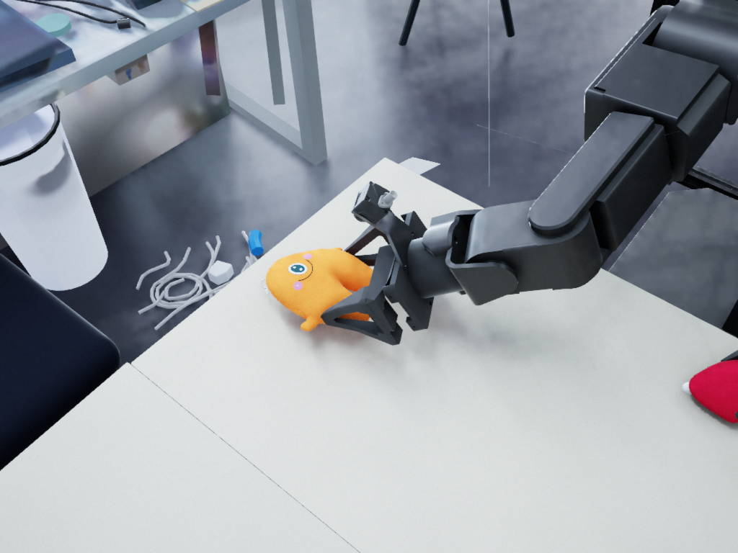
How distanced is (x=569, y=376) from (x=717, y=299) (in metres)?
0.856

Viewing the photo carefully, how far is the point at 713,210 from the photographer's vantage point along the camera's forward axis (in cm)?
160.4

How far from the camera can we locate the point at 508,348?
0.766 meters

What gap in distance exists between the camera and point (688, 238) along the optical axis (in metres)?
1.556

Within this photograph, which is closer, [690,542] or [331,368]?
[690,542]

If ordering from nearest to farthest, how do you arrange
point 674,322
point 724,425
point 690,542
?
point 690,542 < point 724,425 < point 674,322

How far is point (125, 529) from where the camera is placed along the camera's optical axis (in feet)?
2.168

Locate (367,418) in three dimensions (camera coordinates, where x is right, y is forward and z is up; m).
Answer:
(-0.002, 0.721, -0.135)

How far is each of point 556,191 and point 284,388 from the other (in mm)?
319

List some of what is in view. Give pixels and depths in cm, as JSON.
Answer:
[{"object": "orange plush toy", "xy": [317, 286], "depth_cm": 74.5}]

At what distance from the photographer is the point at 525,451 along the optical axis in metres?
0.694

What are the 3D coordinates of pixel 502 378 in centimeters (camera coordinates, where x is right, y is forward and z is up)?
(13.1, 74.4, -10.0)

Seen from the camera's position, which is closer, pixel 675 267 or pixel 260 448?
pixel 260 448

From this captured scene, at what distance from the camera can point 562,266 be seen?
0.641m

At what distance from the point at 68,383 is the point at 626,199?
0.812 m

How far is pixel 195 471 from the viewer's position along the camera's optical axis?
693 millimetres

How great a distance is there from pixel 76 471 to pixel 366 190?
36.9 cm

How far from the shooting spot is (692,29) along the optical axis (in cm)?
70.9
